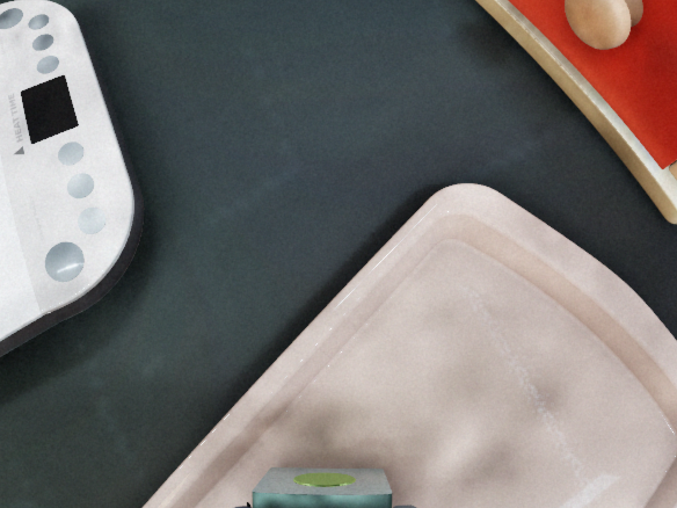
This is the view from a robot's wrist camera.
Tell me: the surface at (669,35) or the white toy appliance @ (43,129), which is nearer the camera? surface at (669,35)
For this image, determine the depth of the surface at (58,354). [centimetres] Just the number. 16.9
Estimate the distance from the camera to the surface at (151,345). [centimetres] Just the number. 16.9
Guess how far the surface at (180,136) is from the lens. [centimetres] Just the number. 18.9
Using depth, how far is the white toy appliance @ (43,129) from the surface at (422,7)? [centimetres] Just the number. 16.4
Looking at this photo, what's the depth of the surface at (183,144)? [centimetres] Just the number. 18.8
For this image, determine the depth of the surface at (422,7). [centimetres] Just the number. 20.1
